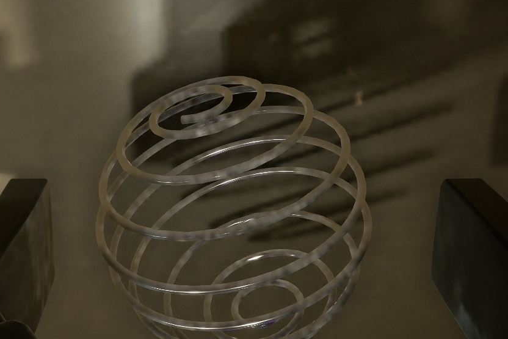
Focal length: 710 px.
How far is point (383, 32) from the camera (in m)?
0.151
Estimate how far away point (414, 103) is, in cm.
15.6
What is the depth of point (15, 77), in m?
0.155
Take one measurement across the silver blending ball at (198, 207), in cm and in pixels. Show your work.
Actual size ≈ 4.7 cm
Edge pixels: (99, 207), (368, 207)
Size in pixels = 368 − 99 = 269 px
